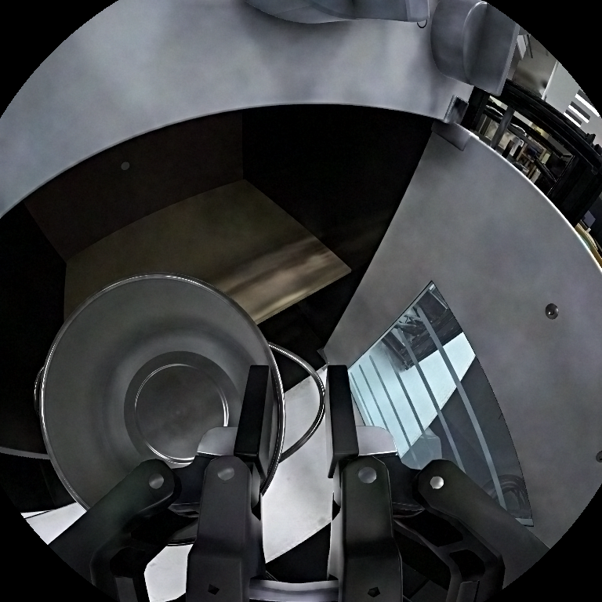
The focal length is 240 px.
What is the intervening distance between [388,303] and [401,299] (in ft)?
0.058

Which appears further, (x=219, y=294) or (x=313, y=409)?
(x=313, y=409)

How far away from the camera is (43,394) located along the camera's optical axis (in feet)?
0.198

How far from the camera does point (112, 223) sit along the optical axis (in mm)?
246

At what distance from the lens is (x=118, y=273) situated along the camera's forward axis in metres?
0.213

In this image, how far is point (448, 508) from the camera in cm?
3.4

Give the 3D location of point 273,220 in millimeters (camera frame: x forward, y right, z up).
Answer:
(274, -33, 95)

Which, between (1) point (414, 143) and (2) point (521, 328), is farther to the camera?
(1) point (414, 143)

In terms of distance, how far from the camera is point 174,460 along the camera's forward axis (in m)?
0.105

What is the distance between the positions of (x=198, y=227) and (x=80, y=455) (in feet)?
0.830

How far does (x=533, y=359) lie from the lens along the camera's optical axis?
7.4 cm

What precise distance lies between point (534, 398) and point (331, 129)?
227mm

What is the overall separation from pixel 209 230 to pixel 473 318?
0.264 metres

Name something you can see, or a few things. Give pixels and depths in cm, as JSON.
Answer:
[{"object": "hob knob", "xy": [445, 67], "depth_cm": 4.6}]

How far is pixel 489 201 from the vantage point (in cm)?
8.2

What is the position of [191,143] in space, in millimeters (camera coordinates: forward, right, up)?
(243, -140, 201)

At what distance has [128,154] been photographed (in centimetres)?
19.7

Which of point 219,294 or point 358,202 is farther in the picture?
point 358,202
